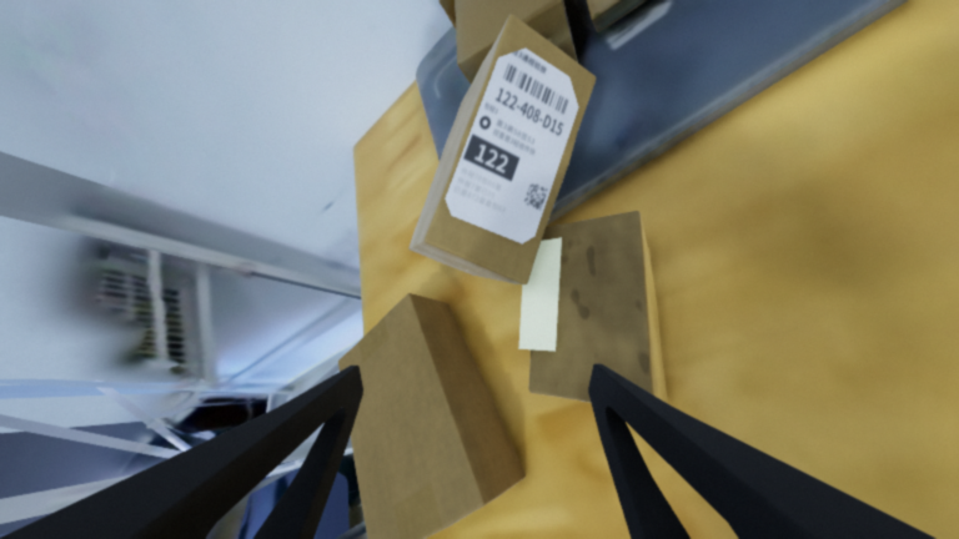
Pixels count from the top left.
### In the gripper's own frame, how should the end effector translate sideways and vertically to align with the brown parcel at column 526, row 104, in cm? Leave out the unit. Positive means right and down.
3.2, -11.1

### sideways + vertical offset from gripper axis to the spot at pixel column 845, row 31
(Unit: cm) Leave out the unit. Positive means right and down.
24.9, -15.6

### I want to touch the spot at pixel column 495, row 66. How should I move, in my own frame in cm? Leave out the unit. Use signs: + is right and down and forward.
1.0, -13.2, 13.5

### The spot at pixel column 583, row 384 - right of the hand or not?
yes

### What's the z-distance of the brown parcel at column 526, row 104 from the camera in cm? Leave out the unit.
19.2

